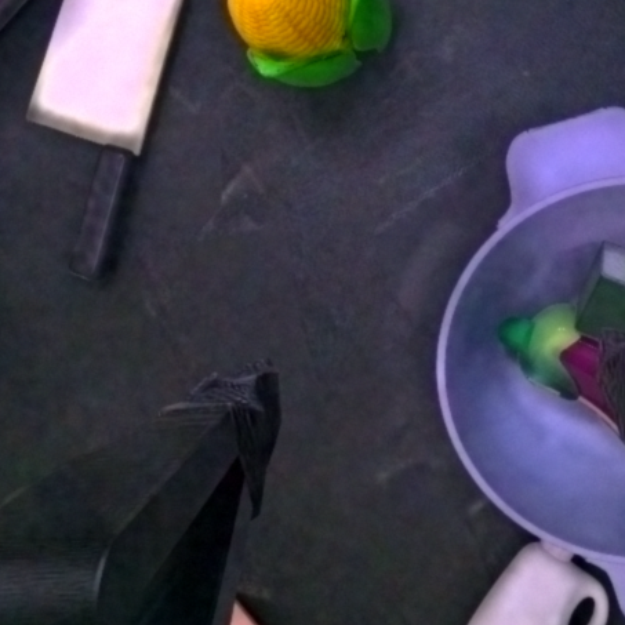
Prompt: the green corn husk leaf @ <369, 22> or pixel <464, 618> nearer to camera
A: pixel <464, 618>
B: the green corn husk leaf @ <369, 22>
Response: B

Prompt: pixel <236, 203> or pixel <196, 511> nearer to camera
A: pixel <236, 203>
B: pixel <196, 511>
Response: B

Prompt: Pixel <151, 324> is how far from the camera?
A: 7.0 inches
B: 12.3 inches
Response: B

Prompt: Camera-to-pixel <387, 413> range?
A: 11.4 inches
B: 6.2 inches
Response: A

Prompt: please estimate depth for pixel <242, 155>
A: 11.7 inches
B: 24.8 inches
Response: A

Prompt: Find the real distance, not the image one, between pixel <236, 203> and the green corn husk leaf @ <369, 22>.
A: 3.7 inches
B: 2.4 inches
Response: A

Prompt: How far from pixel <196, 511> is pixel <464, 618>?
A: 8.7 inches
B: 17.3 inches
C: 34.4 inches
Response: A

